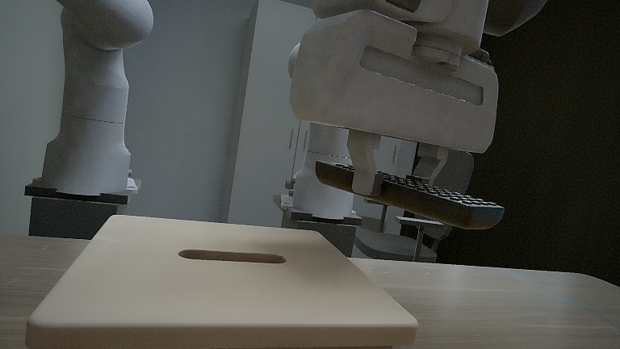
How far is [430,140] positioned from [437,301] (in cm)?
28.3

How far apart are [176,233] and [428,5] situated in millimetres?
218

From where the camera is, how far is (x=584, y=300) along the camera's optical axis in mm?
605

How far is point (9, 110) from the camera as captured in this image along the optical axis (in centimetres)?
150.3

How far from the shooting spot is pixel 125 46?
0.712 meters

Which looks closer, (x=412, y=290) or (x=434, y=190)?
(x=434, y=190)

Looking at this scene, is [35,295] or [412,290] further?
[412,290]

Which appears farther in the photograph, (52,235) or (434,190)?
(52,235)

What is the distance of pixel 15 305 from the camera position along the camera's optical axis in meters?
0.335

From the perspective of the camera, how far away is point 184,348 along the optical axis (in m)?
0.139

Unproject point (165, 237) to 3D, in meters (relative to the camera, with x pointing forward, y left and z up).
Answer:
(0.230, 0.086, -0.038)

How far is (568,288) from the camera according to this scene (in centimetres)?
65.8

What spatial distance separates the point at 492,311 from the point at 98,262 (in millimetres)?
481

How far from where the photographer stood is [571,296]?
0.616m

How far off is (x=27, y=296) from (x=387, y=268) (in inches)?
18.06

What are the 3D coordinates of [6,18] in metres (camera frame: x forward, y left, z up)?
(1.406, 1.101, 0.566)

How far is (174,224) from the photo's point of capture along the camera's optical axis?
262 millimetres

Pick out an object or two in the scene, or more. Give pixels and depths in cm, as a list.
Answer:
- black remote control (464,205): 23.9 cm
